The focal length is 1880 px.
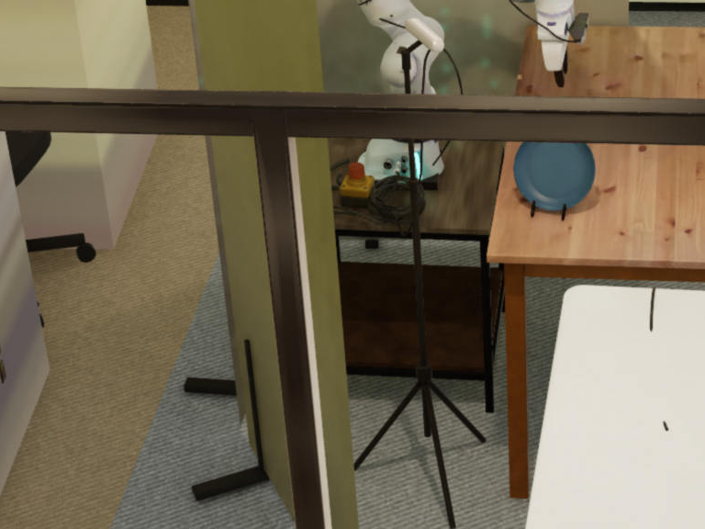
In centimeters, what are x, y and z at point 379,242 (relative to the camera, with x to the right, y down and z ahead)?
(8.2, -6.5, 570.0)

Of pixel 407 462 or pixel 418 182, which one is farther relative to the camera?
pixel 407 462

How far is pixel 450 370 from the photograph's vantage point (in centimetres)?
491.4

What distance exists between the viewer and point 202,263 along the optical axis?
223.19 inches

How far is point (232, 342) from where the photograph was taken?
15.812ft

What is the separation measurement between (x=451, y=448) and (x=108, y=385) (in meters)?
0.99

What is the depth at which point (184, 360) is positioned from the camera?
5.25 meters

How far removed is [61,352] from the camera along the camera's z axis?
5.33m

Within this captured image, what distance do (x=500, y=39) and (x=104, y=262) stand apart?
139.4cm

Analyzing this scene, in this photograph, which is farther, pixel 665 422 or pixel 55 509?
pixel 55 509

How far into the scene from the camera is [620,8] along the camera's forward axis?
517.8 cm

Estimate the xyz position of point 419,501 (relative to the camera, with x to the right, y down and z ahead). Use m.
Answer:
(0.165, 0.590, 4.677)

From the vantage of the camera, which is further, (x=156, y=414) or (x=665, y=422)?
(x=156, y=414)

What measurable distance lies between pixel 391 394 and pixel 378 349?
15.1cm

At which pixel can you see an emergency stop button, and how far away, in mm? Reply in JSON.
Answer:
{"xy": [352, 188], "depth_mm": 4722}

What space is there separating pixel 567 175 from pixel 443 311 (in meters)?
0.86

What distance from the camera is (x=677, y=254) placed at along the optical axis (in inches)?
164.94

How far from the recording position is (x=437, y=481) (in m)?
4.74
